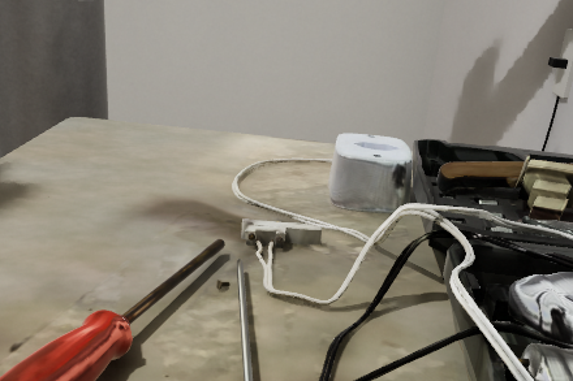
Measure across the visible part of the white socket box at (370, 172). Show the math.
Actual size: about 6.8 cm
Opposite edges: (331, 170), (411, 176)
Apparent size = sqrt((411 - 331)^2 + (176 - 170)^2) = 80 px
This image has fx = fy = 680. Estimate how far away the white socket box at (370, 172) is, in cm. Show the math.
Distance from the camera = focal length * actual size / apparent size = 680 * 6.8 / 80 = 57.8 cm
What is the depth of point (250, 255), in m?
0.47
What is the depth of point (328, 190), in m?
0.62
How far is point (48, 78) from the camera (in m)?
0.91
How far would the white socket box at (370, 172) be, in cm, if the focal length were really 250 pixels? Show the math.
Distance from the camera = focal length * actual size / apparent size = 250 * 6.8 / 80 = 21.2 cm
